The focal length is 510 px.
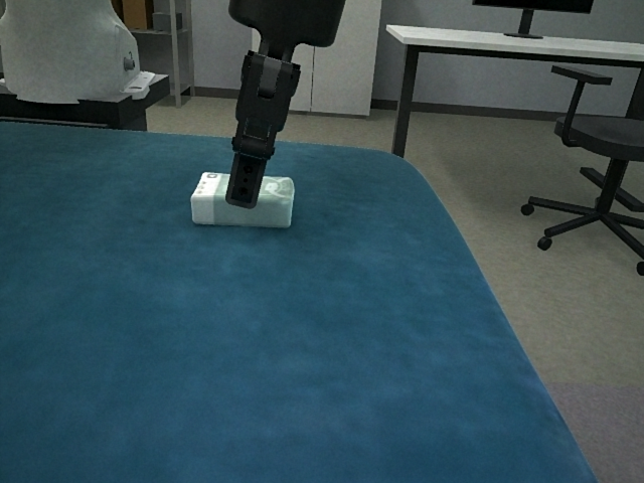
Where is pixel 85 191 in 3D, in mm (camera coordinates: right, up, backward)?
(-199, 42, -428)

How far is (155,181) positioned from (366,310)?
0.256 metres

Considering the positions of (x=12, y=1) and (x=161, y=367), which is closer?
(x=161, y=367)

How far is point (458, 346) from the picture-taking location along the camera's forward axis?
0.275 m

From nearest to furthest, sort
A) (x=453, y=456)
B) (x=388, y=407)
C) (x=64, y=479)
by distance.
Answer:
(x=64, y=479), (x=453, y=456), (x=388, y=407)

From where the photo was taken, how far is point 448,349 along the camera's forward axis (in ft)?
0.892

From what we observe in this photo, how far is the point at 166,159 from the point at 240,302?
27.1 cm

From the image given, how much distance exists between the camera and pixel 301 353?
0.856ft

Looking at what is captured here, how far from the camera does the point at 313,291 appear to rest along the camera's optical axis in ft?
1.031

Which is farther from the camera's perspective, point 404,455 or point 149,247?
point 149,247

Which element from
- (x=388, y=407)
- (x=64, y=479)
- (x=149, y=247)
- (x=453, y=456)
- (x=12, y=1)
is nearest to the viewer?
(x=64, y=479)

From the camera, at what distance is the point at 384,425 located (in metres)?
0.222

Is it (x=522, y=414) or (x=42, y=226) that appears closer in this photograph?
(x=522, y=414)

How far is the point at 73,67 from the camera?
0.601 meters

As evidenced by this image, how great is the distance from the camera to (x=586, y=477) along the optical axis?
20.5cm

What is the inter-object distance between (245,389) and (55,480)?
81mm

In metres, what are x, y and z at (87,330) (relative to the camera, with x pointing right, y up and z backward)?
(-0.123, -0.047, -0.266)

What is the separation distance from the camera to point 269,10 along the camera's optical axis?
31.3cm

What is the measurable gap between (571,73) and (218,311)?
77.70 inches

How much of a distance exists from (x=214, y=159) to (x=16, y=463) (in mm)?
373

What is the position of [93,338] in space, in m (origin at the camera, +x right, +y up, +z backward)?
(-0.117, -0.050, -0.260)

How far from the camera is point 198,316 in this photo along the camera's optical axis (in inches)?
11.15

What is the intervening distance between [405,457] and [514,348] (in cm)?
10.3
